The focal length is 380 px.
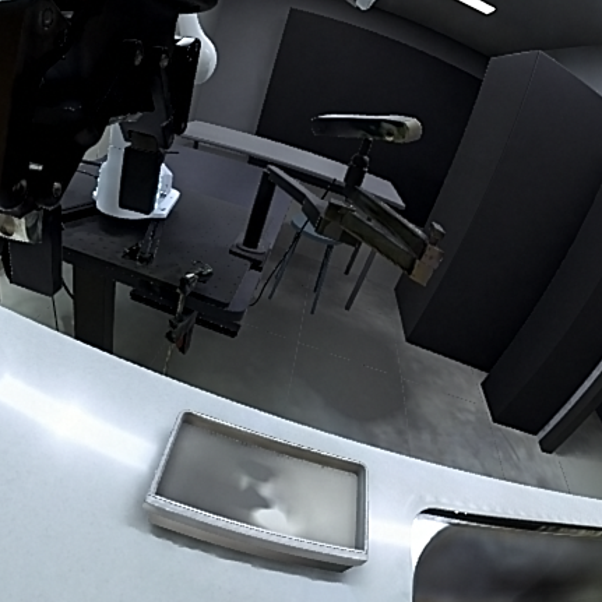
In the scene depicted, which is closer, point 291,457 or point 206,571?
point 206,571

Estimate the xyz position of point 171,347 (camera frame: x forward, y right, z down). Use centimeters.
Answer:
(67.8, -24.3, 8.7)

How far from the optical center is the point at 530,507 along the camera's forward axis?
0.363 metres

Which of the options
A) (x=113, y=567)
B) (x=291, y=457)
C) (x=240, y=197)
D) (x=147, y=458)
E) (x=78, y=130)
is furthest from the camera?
(x=240, y=197)

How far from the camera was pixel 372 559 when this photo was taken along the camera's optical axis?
26.4cm

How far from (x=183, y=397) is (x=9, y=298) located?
1657mm

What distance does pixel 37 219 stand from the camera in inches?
3.84

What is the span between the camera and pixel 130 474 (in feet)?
0.836

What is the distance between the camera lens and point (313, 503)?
0.282 meters

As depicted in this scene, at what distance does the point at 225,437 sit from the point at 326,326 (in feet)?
6.038

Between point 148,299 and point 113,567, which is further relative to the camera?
point 148,299

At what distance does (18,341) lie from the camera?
30.9 centimetres

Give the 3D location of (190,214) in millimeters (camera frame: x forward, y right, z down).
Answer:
(905, -272, -220)

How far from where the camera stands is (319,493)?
0.292m

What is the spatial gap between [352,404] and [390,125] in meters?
1.422

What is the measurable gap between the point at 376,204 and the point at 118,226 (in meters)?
0.553

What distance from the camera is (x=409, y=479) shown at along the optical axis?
35.0 centimetres
